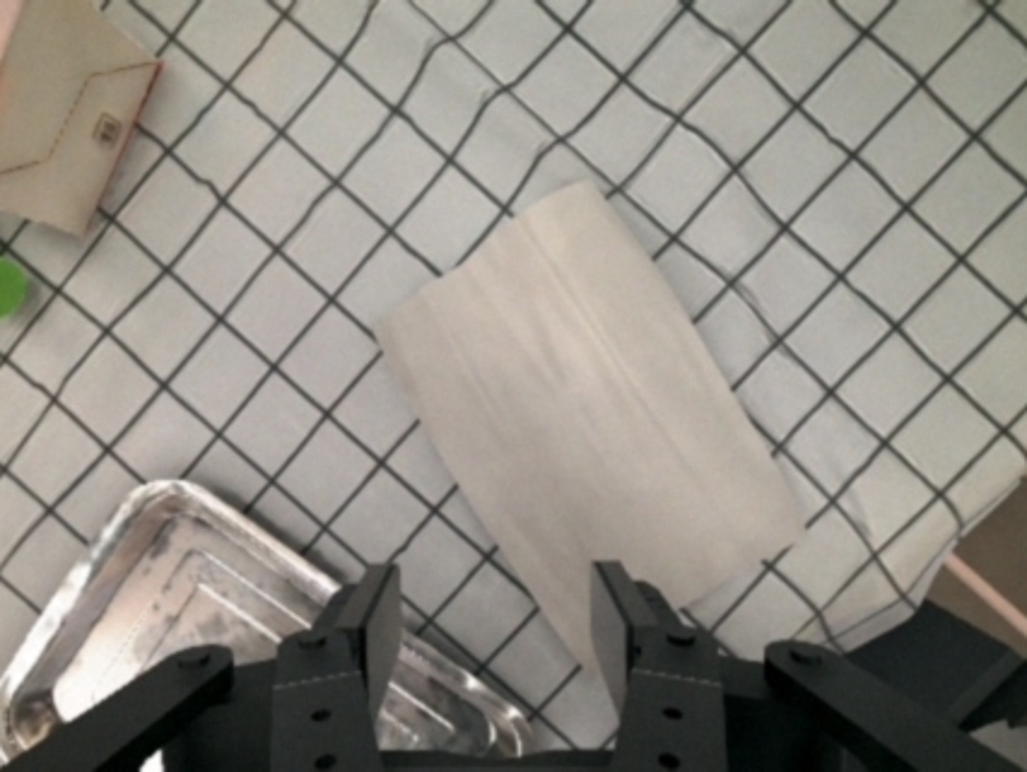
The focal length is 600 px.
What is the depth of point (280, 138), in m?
0.311
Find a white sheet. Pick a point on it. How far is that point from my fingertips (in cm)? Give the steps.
Where the fingertips would meet: at (495, 607), depth ≈ 14.4 cm
White sheet: at (693, 495), depth ≈ 31.1 cm
Ahead = object depth - fingertip depth = 31.1 - 14.4 = 16.7 cm
Right of the fingertips ≈ 10.9 cm
Down from the fingertips ≈ 0.4 cm
Distance = √(ahead² + right² + down²) = √(16.7² + 10.9² + 0.4²) = 19.9 cm
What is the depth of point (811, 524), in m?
0.311
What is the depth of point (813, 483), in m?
0.309
